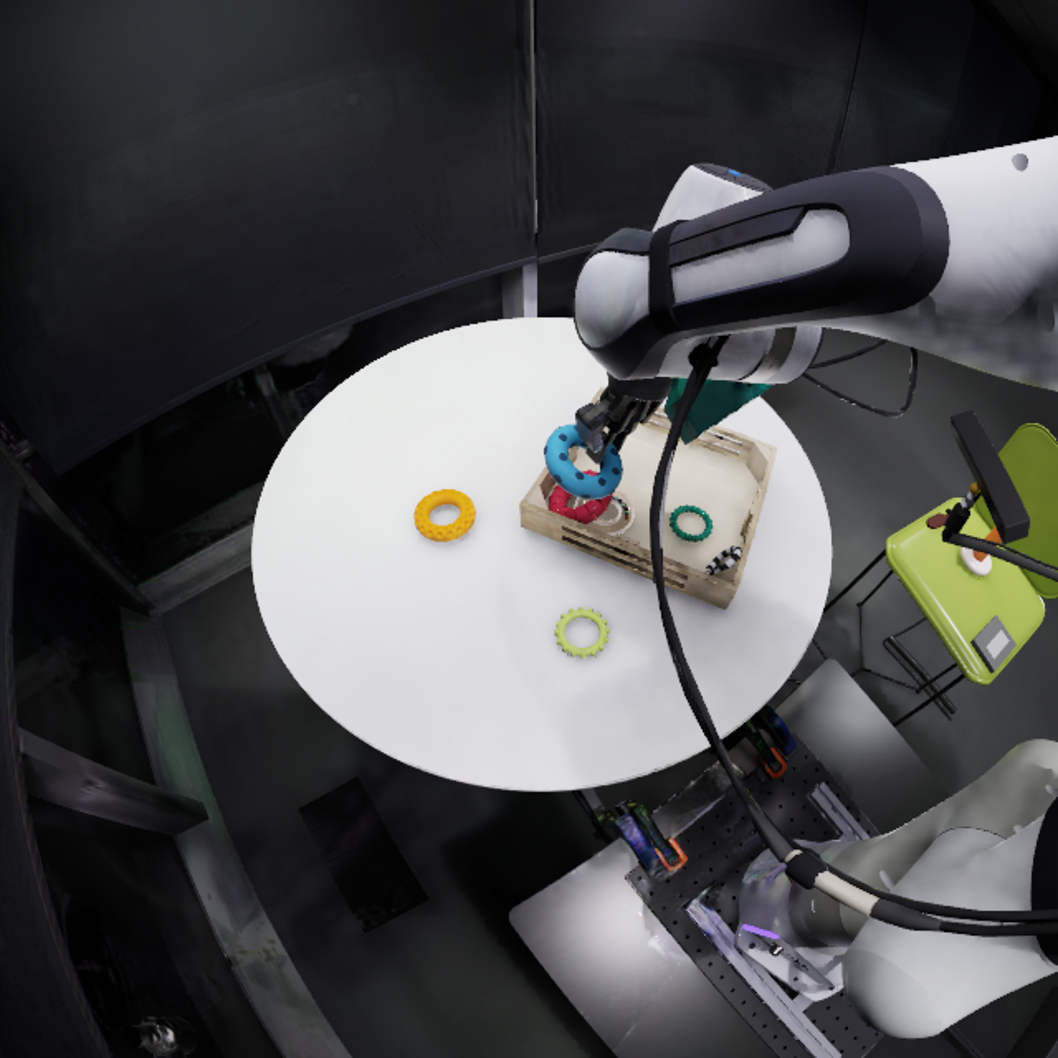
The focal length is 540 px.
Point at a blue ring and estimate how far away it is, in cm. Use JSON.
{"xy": [595, 483], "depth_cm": 57.9}
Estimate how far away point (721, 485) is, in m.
0.783
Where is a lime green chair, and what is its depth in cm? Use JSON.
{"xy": [934, 576], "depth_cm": 102.6}
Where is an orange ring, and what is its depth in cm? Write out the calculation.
Position in the image: (462, 521)
Endpoints: (413, 515), (475, 515)
Apparent size = 475 - 413 = 62 px
Real size ≈ 8.7 cm
Depth = focal length * real size / apparent size = 540 * 8.7 / 62 = 75.8 cm
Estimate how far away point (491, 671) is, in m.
0.621
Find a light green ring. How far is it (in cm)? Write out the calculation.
Position in the image: (584, 614)
Endpoints: (557, 628), (607, 637)
Apparent size = sqrt((607 - 557)^2 + (637 - 628)^2) = 51 px
Real size ≈ 6.2 cm
Depth = focal length * real size / apparent size = 540 * 6.2 / 51 = 65.6 cm
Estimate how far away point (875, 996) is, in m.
0.177
